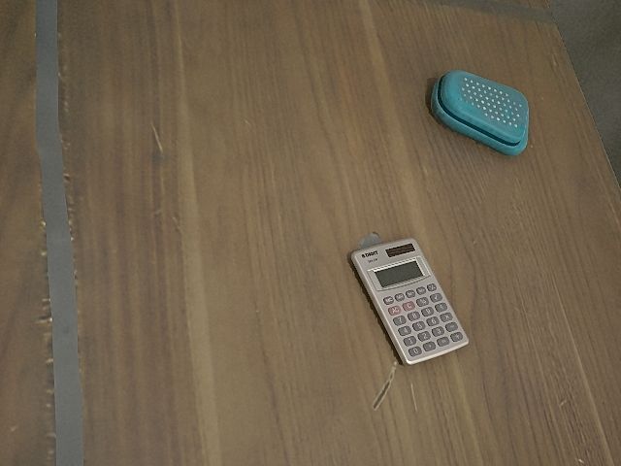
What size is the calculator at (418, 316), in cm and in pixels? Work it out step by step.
Real span ≈ 8.8 cm
Opposite edges: (382, 243), (438, 356)
Span in pixels = √((438 - 382)² + (356 - 243)²) = 126 px
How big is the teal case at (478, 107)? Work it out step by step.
Real span ≈ 8.6 cm
Opposite edges: (433, 86), (527, 130)
Span in pixels = √((527 - 433)² + (130 - 86)²) = 104 px
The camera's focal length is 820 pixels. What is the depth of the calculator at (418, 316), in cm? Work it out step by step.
Depth = focal length × real span / span in pixels = 820 × 8.8 / 126 = 57.3 cm
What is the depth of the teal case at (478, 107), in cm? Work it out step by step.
Depth = focal length × real span / span in pixels = 820 × 8.6 / 104 = 67.8 cm
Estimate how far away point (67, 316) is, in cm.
47.2
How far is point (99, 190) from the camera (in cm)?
52.2
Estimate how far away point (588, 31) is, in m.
1.18
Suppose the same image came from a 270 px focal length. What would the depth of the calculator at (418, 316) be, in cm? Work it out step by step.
Depth = focal length × real span / span in pixels = 270 × 8.8 / 126 = 18.9 cm
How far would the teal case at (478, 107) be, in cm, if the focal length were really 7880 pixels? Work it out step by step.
Depth = focal length × real span / span in pixels = 7880 × 8.6 / 104 = 651.6 cm
